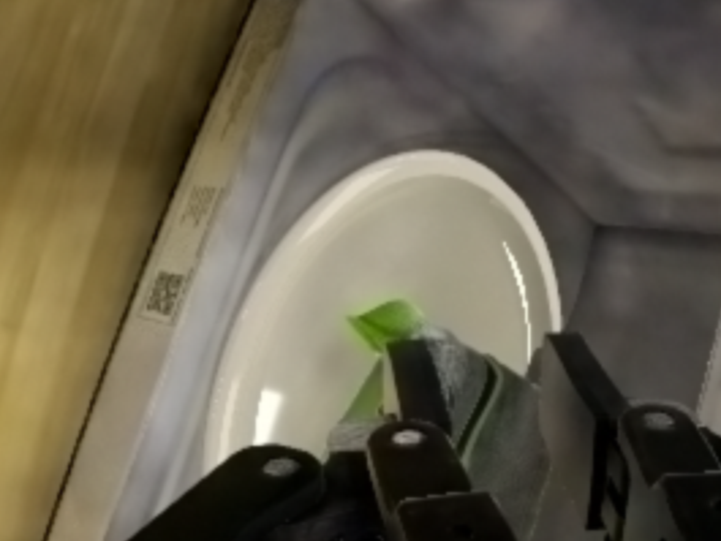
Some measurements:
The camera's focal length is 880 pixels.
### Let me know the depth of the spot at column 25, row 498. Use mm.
306 mm

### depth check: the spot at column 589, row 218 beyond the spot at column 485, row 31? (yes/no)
yes

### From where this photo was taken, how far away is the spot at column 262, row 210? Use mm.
314 mm

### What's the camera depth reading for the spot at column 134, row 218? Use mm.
332 mm

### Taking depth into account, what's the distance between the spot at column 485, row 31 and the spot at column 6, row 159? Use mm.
197 mm

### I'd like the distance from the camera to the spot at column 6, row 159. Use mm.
289 mm

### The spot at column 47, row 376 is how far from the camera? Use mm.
310 mm

